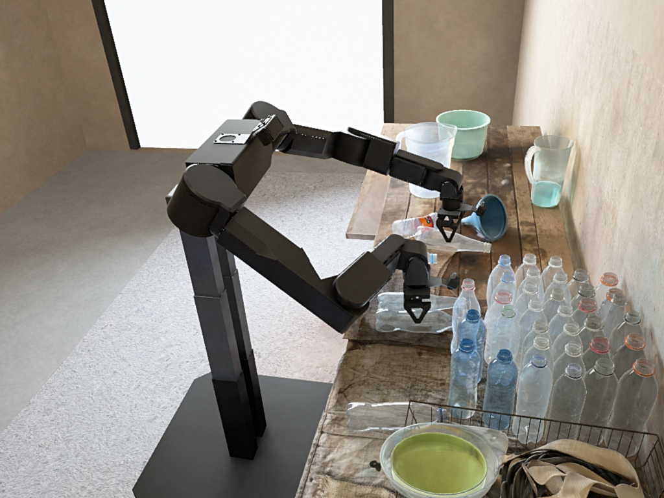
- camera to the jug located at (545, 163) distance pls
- ~6.6 feet.
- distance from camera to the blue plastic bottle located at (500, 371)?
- ~4.0 feet.
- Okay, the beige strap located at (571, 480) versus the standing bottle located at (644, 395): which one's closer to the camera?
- The beige strap.
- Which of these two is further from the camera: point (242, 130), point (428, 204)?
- Point (428, 204).
